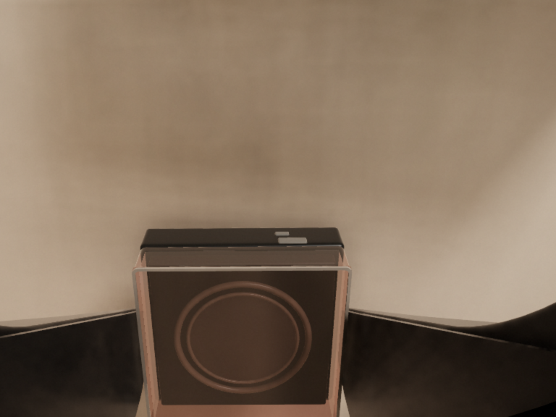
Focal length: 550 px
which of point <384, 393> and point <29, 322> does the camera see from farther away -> Point <384, 393>.
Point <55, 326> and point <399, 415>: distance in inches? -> I'd say 2 in.
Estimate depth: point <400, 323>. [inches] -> Roughly 3 in from the viewpoint.
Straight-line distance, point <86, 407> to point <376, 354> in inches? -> It comes to 2 in.
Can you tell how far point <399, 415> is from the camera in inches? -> Close to 3 in.
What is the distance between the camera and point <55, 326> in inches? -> It's roughly 3 in from the lens.
